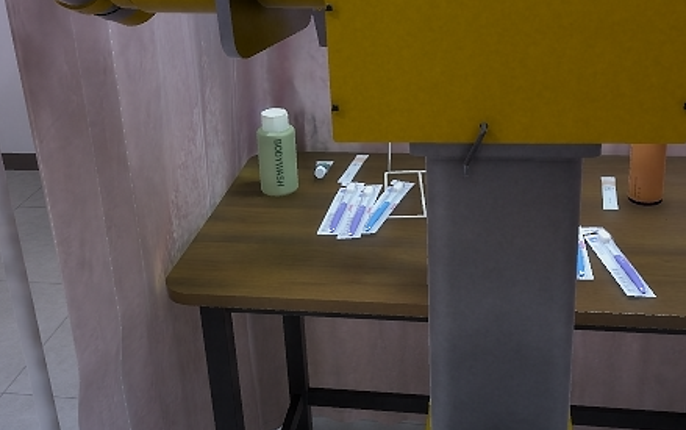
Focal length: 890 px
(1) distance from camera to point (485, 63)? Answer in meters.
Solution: In camera coordinates, point (485, 63) has a depth of 0.77 meters.
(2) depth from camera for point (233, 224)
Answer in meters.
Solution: The distance from the camera to point (233, 224) comes out to 1.58 meters.
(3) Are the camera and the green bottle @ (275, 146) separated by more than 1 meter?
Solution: yep
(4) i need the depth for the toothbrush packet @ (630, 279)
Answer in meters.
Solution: The toothbrush packet @ (630, 279) is at a depth of 1.31 meters.
